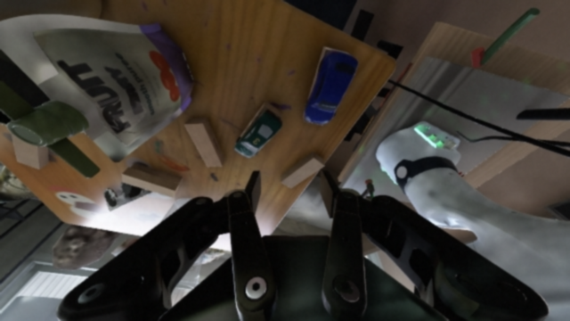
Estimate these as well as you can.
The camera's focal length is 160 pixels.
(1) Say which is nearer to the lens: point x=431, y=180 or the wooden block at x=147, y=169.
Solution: the wooden block at x=147, y=169
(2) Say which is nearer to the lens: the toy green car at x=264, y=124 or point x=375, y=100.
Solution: the toy green car at x=264, y=124
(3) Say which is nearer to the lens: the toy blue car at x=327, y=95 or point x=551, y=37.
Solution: the toy blue car at x=327, y=95
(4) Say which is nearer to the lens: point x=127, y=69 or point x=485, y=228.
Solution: point x=127, y=69
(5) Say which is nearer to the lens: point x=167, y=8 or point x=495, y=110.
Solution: point x=167, y=8
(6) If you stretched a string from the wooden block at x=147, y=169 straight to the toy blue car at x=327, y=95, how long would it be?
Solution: 306 mm
